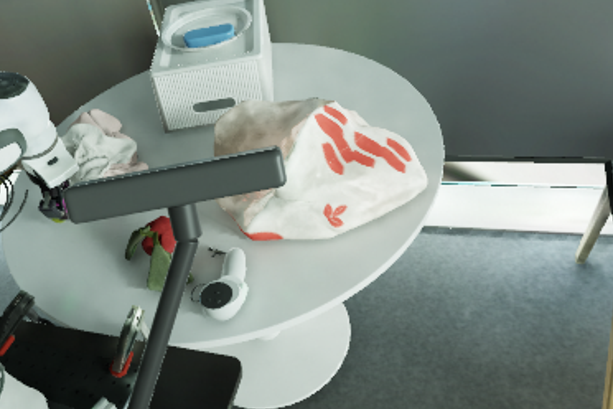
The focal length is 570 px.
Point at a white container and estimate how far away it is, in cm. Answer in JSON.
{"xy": [173, 38], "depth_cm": 144.6}
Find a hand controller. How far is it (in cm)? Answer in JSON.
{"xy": [233, 284], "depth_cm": 99.8}
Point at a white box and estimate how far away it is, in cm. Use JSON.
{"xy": [234, 65], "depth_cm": 131.0}
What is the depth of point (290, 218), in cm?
105.5
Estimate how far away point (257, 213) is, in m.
1.062
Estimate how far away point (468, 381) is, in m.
1.602
